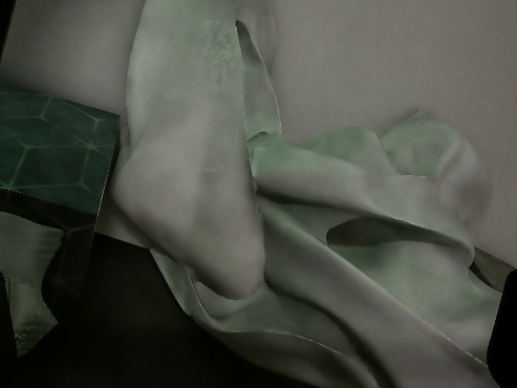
### Operator question: how far should I jog the arm left/right and up/down to center on the spot at (327, 61)?
[A] 9 cm right, 1 cm up
[B] 9 cm left, 1 cm up
A

### Does the spot at (54, 276) lie left or right of the jaws?
[A] right
[B] left
B

### you're the gripper. is the white crumpled cloth at (242, 258) less than 50 cm from your fingertips?
[A] Yes
[B] No
A

### Fingertips: closer than 40 cm to the spot at (385, 262)?
[A] Yes
[B] No
A

### what is distance of the spot at (327, 61) to the camera
[A] 137 cm
[B] 72 cm
[C] 38 cm
C

### Report the spot at (54, 276)'s offset above or below the gripper's aim line in the gripper's frame.
[A] 11 cm up
[B] 11 cm down
B

